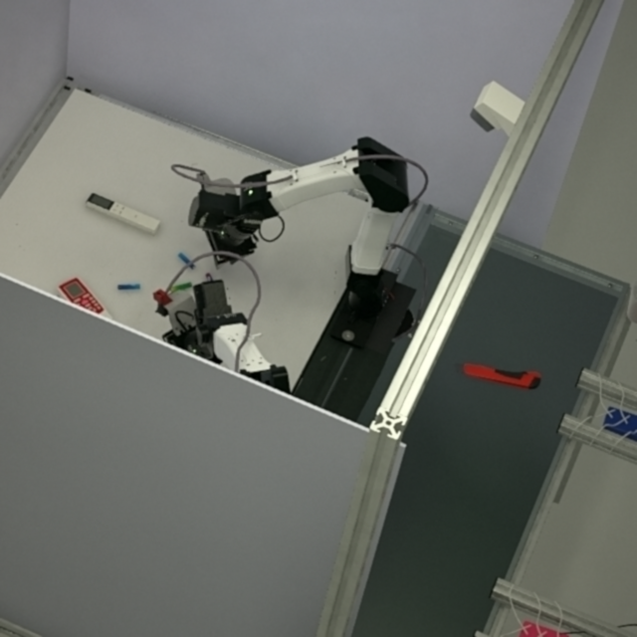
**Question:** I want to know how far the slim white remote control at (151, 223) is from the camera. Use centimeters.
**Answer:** 435

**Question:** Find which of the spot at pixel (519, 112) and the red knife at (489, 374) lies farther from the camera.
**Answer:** red knife at (489, 374)

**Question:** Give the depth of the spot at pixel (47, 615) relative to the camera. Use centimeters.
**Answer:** 377

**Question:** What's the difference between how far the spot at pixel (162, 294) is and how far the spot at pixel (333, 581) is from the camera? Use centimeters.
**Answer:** 70

